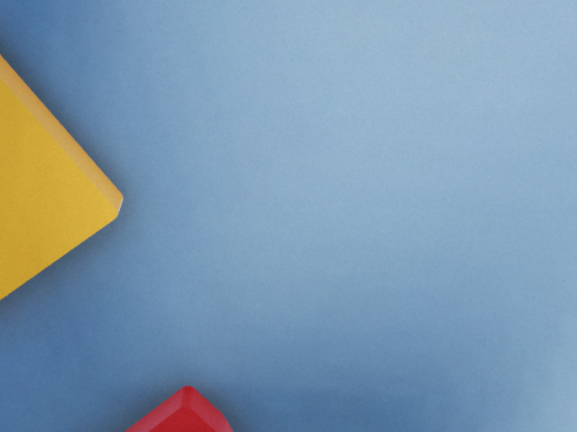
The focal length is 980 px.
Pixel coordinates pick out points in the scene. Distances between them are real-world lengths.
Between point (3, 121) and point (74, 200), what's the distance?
0.4 inches
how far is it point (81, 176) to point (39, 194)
0.2 inches
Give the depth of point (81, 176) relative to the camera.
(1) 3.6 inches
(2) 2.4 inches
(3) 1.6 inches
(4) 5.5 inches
1
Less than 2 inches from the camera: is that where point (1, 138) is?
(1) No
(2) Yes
1
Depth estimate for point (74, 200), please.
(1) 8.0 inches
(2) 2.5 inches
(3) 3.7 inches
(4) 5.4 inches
3
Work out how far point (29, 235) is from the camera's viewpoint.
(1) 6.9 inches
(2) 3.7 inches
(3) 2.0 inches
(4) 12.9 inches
2
